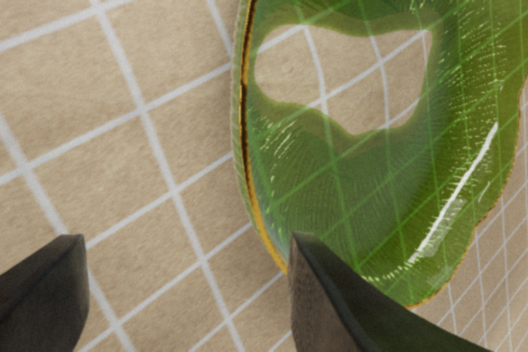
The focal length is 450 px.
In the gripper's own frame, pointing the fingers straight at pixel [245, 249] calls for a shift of 2 cm right and 5 cm down.
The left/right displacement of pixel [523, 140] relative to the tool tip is 28 cm right.
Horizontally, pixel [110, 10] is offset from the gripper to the left.
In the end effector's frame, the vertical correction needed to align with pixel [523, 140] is 6 cm down.
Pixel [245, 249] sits 23 cm from the camera.
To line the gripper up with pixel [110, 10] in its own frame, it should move 3 cm left and 7 cm up.
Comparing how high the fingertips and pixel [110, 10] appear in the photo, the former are lower.
